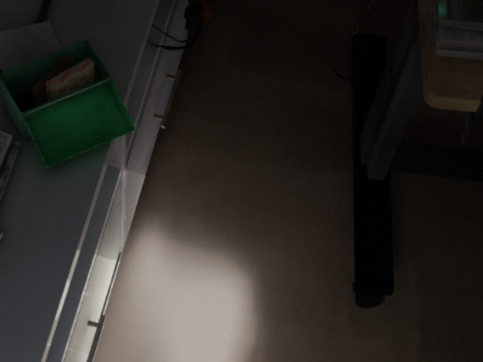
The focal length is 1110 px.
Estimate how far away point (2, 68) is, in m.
1.649
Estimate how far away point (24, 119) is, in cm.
156.1
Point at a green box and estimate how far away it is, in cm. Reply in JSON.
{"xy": [71, 120], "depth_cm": 159.6}
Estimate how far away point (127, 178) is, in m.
1.937
